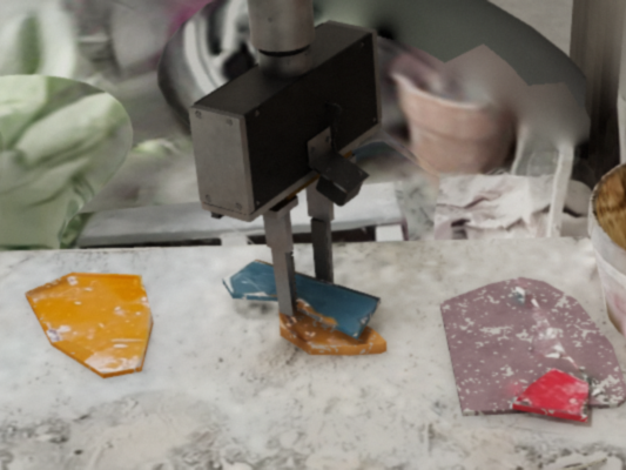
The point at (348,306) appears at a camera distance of 1.29 m.
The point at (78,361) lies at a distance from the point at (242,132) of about 0.23 m.
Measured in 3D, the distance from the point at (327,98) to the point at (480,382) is 0.22 m.
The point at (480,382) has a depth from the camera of 1.23 m.
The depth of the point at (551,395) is 1.21 m.
